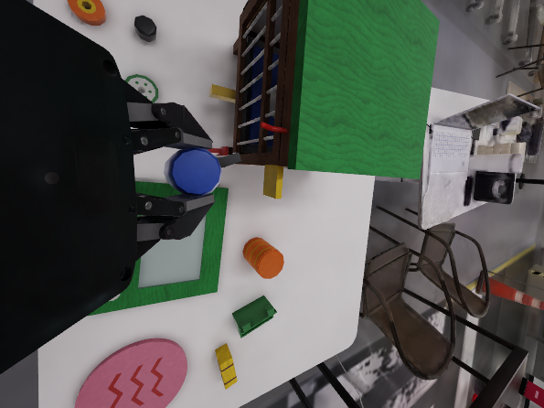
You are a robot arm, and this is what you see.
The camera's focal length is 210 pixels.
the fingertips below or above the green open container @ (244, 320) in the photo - Above
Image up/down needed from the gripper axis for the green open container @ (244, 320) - Down
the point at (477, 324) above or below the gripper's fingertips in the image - Below
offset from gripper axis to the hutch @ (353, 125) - Right 125mm; up 40mm
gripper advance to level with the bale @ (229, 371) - 152mm
